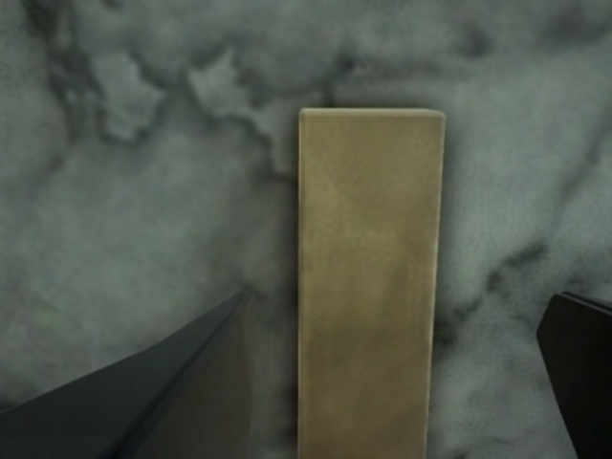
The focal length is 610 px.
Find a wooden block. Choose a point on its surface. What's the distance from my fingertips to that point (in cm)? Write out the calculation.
Where the fingertips would meet: pixel (400, 310), depth ≈ 10.2 cm
Wooden block: pixel (387, 267), depth ≈ 11.0 cm
Forward = object depth − fingertip depth = 11.0 − 10.2 = 0.8 cm
Right of the fingertips ≈ -0.1 cm
Down from the fingertips ≈ -0.7 cm
Straight-line distance = √(forward² + right² + down²) = √(0.8² + (-0.1)² + (-0.7)²) = 1.1 cm
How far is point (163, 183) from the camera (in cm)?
12.0
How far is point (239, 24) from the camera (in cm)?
11.4
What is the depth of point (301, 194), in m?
0.107
